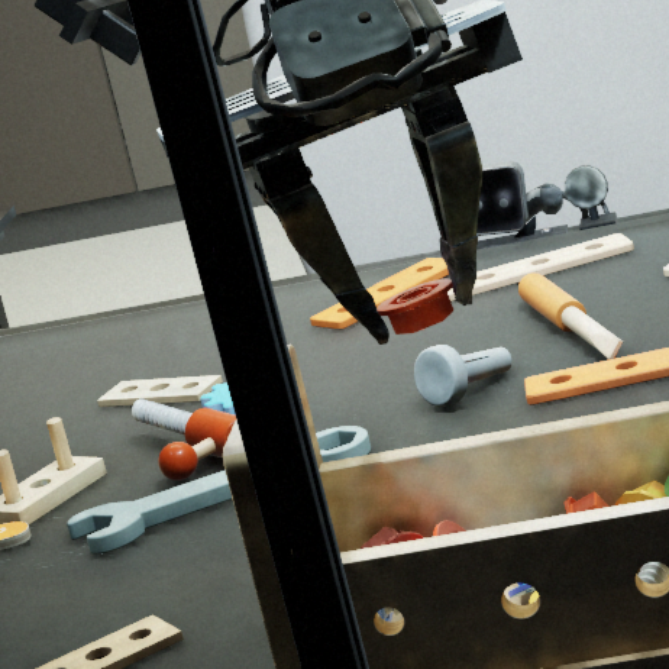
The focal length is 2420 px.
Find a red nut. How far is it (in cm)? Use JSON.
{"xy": [423, 310], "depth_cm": 101.7}
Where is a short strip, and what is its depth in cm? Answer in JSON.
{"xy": [149, 627], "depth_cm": 110.6}
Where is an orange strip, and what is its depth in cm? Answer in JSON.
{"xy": [668, 356], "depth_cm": 130.1}
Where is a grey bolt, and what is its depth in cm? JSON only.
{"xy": [446, 365], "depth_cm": 130.4}
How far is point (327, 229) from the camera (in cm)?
98.5
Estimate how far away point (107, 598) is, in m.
1.163
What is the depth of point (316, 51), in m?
0.897
